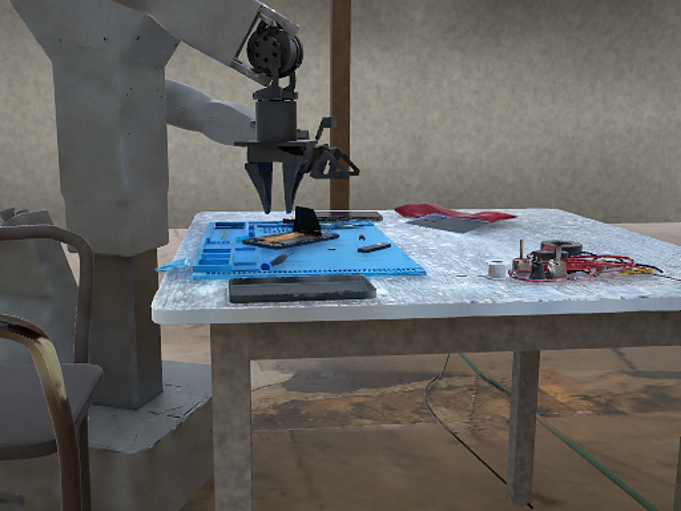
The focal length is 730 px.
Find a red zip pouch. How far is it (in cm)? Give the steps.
Location: (496, 216)
Endpoints: (394, 210), (517, 216)
Apparent size = sqrt((517 - 394)^2 + (216 - 210)^2) = 123 px
True size ≈ 25.0 cm
Distance from the camera = focal length * true size / apparent size = 730 * 25.0 / 123 = 148.4 cm
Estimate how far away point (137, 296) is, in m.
1.568
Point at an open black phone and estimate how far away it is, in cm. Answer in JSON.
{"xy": [273, 241], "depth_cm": 112.7}
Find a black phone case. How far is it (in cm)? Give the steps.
Location: (279, 290)
Endpoints: (228, 291), (373, 286)
Apparent size = sqrt((373 - 228)^2 + (291 - 286)^2) = 145 px
True size ≈ 17.3 cm
Distance from the camera = focal length * true size / apparent size = 730 * 17.3 / 145 = 87.1 cm
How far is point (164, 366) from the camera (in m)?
1.866
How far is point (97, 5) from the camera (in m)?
1.410
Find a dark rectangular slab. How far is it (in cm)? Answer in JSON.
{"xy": [303, 222], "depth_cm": 119.9}
